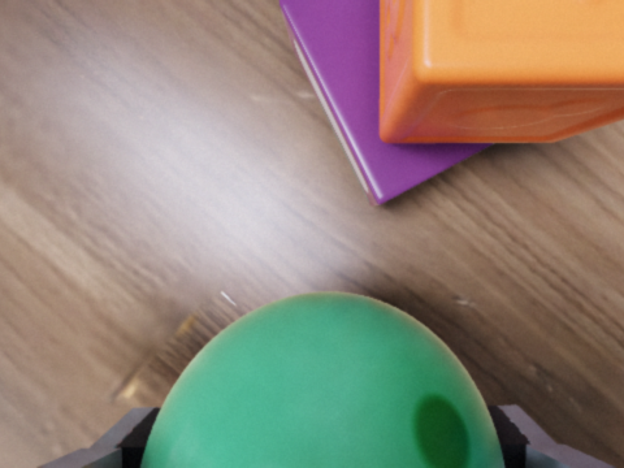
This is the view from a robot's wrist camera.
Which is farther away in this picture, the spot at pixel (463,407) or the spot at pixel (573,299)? the spot at pixel (573,299)
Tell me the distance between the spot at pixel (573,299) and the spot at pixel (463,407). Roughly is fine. about 11 cm
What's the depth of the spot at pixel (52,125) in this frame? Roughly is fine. about 15 cm
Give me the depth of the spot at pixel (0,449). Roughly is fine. about 15 cm
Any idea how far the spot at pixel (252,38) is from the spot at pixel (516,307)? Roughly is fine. about 15 cm
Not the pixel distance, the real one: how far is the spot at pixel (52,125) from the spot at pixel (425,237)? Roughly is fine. about 15 cm
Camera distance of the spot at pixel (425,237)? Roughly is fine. about 14 cm
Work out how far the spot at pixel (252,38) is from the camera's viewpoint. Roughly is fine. about 14 cm
